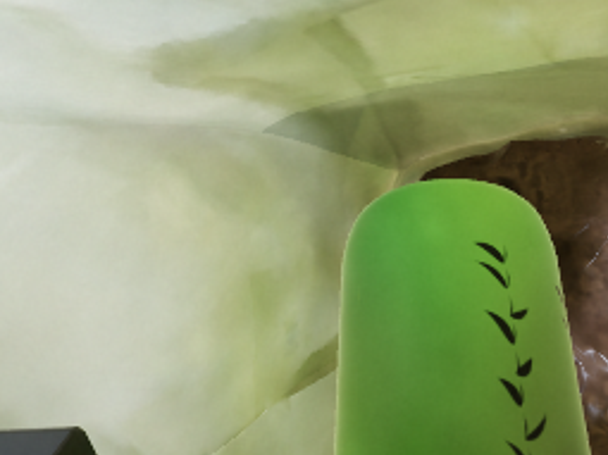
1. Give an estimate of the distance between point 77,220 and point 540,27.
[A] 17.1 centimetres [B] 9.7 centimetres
[B] 9.7 centimetres
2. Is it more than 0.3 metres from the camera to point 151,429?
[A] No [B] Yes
[A] No
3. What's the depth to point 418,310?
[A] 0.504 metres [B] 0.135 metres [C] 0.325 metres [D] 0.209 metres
[B] 0.135 metres
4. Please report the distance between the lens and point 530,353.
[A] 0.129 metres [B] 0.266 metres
[A] 0.129 metres
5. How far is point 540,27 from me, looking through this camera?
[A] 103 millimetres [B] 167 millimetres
[A] 103 millimetres
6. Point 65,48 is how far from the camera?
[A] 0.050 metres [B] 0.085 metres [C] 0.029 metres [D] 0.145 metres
[B] 0.085 metres
